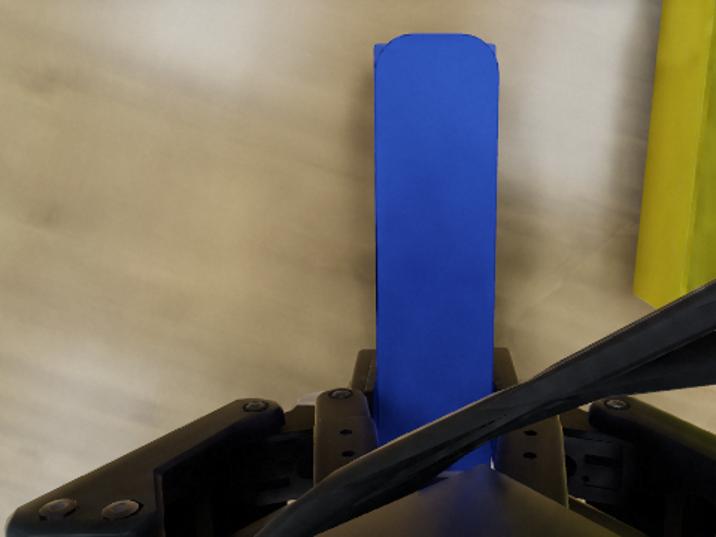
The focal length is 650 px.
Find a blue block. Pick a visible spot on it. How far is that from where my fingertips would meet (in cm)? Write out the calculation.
Where the fingertips would meet: pixel (431, 383), depth ≈ 19.5 cm
Blue block: pixel (425, 217), depth ≈ 14.9 cm
Ahead = object depth − fingertip depth = 14.9 − 19.5 = -4.6 cm
Right of the fingertips ≈ -0.2 cm
Down from the fingertips ≈ -4.7 cm
Straight-line distance = √(ahead² + right² + down²) = √((-4.6)² + (-0.2)² + (-4.7)²) = 6.6 cm
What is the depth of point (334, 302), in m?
0.21
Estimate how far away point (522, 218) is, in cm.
20.5
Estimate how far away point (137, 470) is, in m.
0.11
